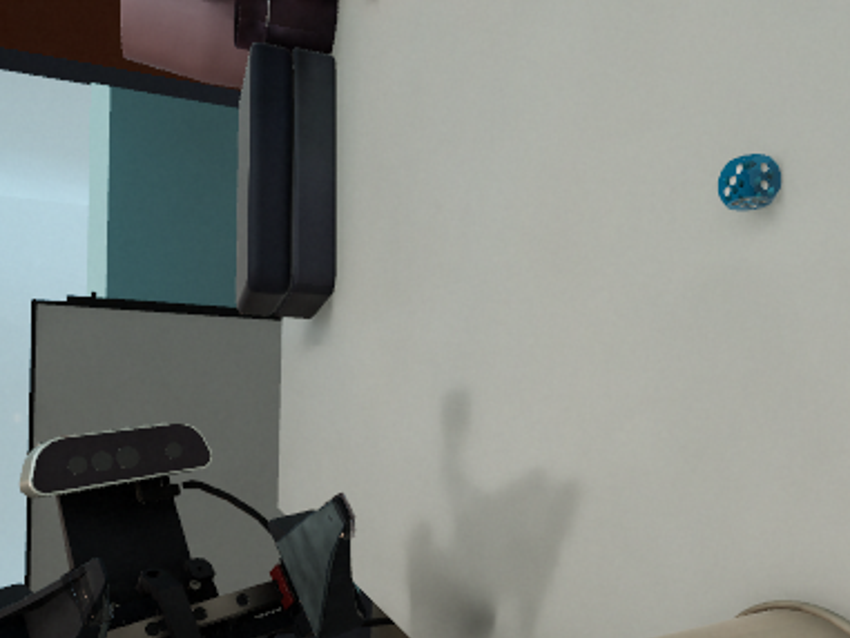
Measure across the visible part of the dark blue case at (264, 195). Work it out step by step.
Physical span ≈ 27.7 cm
Edge pixels: (263, 316), (266, 44)
Span in pixels = √((266 − 263)² + (316 − 44)²) = 272 px
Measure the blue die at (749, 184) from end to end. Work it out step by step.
Physical span ≈ 1.5 cm
Edge pixels: (749, 153), (749, 209)
Span in pixels = 209 − 153 = 56 px
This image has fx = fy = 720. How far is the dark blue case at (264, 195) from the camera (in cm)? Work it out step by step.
Depth = focal length × physical span ÷ span in pixels = 720 × 27.7 ÷ 272 = 73.3 cm
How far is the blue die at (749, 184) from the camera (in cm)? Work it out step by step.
Depth = focal length × physical span ÷ span in pixels = 720 × 1.5 ÷ 56 = 19.3 cm
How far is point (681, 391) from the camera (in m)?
0.24
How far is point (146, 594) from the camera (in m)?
0.32
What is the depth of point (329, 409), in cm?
76.0
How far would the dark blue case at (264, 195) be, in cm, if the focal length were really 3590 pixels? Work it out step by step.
Depth = focal length × physical span ÷ span in pixels = 3590 × 27.7 ÷ 272 = 365.6 cm
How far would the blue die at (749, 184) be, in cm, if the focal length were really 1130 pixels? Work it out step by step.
Depth = focal length × physical span ÷ span in pixels = 1130 × 1.5 ÷ 56 = 30.3 cm
